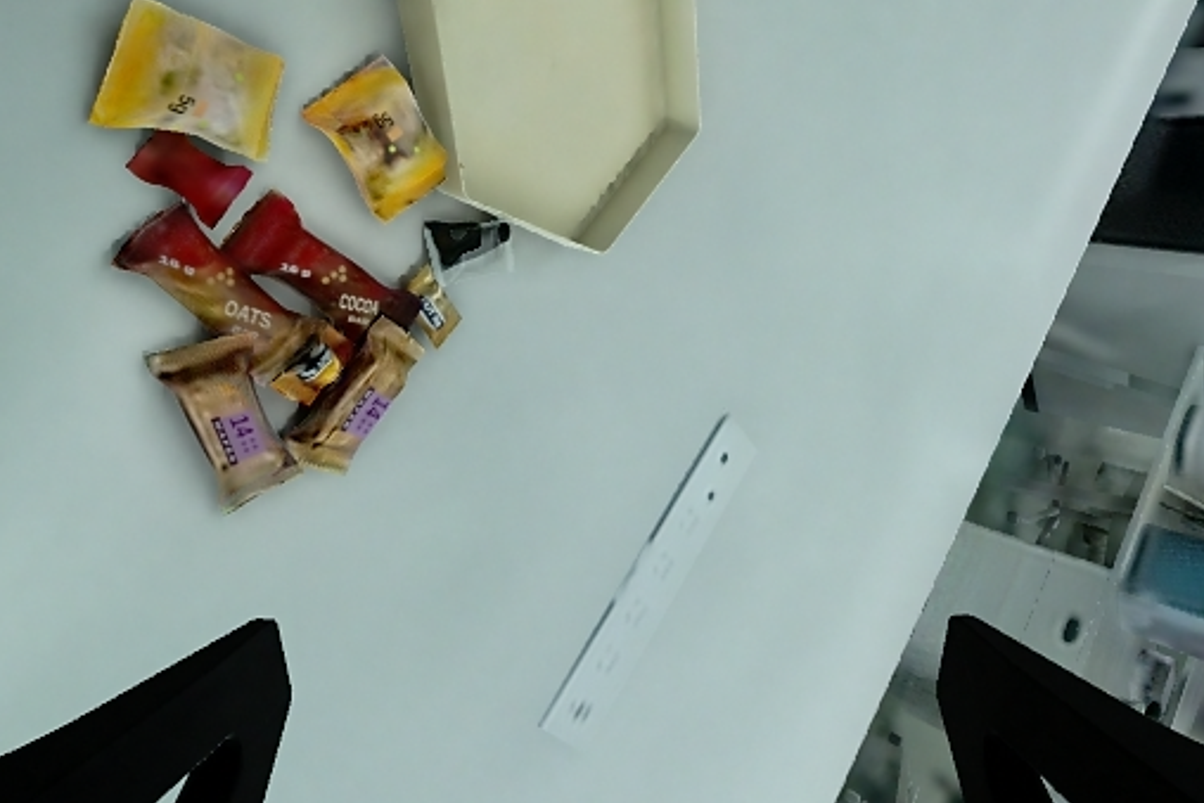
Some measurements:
In reality, the yellow wrapped candy at (399, 176) is 4.4 cm wide.
The physical length of the yellow wrapped candy at (399, 176) comes to roughly 6.5 cm.
Looking at the small red wrapped sweet at (167, 152) and the yellow wrapped candy at (399, 176), what sits nearer the lens is the small red wrapped sweet.
